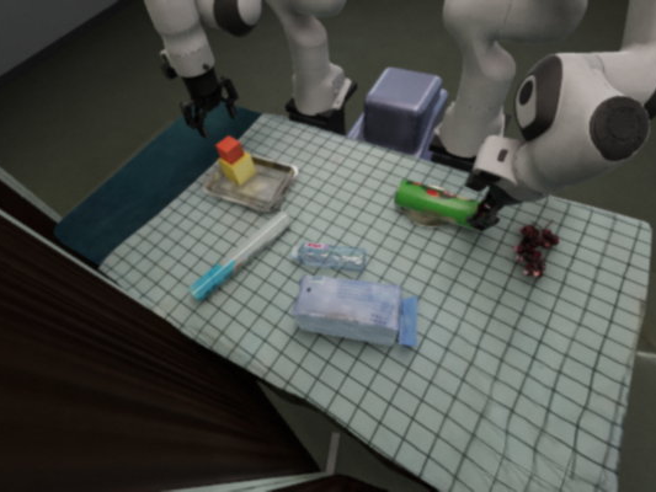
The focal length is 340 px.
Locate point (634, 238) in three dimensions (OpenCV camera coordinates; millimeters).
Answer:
(684, -18, 801)

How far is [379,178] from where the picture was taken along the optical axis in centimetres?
95.7

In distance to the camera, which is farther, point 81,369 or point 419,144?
point 419,144

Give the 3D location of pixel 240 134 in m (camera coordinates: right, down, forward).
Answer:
(-0.296, -0.373, 1.117)

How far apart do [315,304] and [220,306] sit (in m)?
0.261

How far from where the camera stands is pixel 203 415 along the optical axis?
1.388ft

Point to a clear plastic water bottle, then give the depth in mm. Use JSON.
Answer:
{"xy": [318, 251], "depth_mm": 781}

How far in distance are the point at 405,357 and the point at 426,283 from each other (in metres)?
0.176

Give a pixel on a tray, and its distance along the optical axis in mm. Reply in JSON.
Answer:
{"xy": [262, 185], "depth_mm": 979}

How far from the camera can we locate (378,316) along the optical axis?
635 mm

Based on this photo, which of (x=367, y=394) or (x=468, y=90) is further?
(x=468, y=90)

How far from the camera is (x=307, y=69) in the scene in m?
0.995

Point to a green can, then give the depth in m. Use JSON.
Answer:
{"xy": [414, 201], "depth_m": 0.827}

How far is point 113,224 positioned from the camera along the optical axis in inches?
37.42

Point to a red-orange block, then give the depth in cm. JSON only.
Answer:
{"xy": [228, 150], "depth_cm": 89.8}

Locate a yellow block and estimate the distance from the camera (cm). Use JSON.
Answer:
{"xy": [240, 174], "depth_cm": 95.9}

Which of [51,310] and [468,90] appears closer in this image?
[51,310]

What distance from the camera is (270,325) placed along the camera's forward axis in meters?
0.748

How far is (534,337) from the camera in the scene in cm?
69.9

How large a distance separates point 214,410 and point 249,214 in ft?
1.792

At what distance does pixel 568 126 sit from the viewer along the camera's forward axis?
432 mm

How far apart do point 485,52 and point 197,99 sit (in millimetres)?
643
